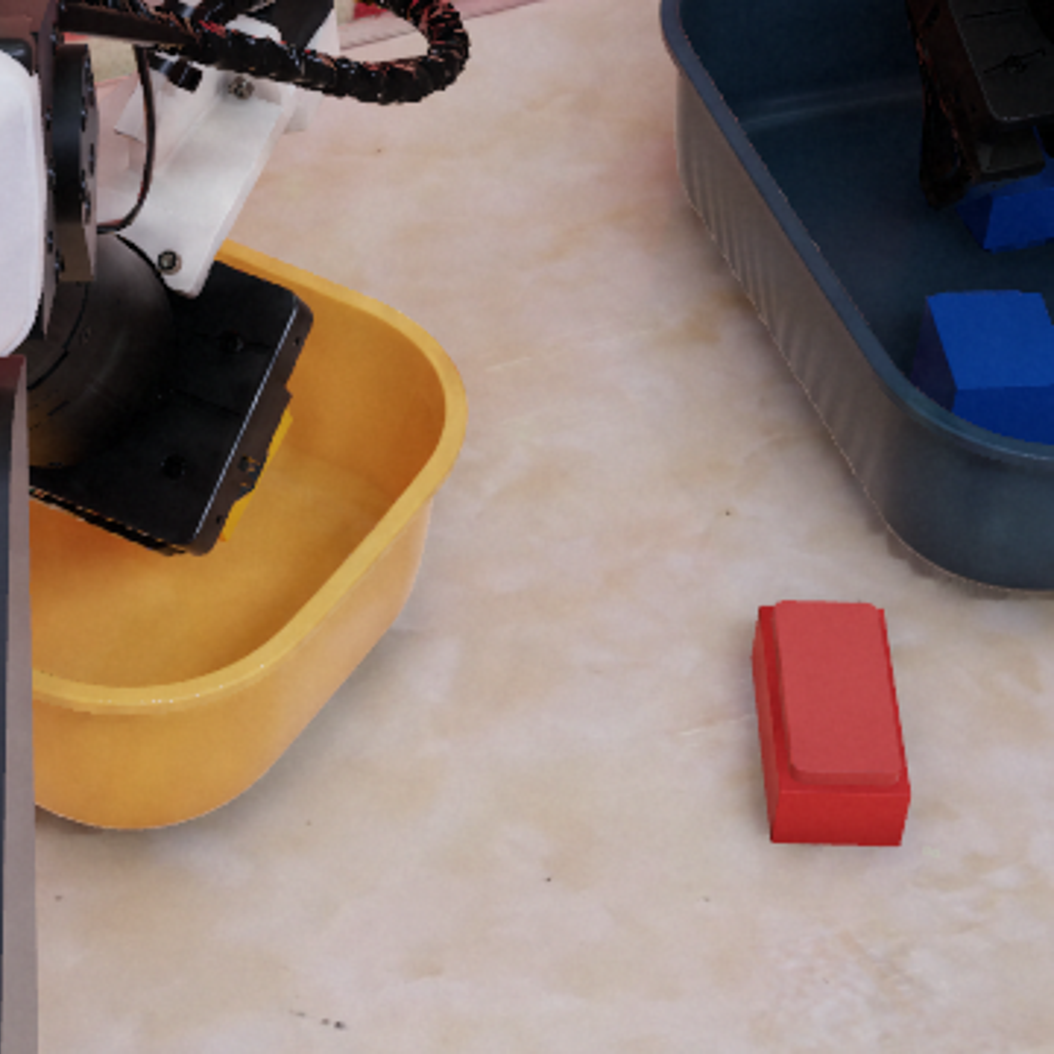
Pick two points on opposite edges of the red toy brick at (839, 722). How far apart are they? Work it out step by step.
Actual size ≈ 3.6 cm
Edges: (758, 731), (898, 717)
Size in pixels = sqrt((898 - 758)^2 + (731 - 717)^2) = 141 px
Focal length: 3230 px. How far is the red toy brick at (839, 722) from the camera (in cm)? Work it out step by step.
Depth = focal length * actual size / size in pixels = 3230 * 3.6 / 141 = 82.5 cm
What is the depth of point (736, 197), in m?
0.921
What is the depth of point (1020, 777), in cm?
81.6
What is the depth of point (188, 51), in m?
0.638
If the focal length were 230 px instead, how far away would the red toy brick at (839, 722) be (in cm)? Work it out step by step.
Depth = focal length * actual size / size in pixels = 230 * 3.6 / 141 = 5.9 cm
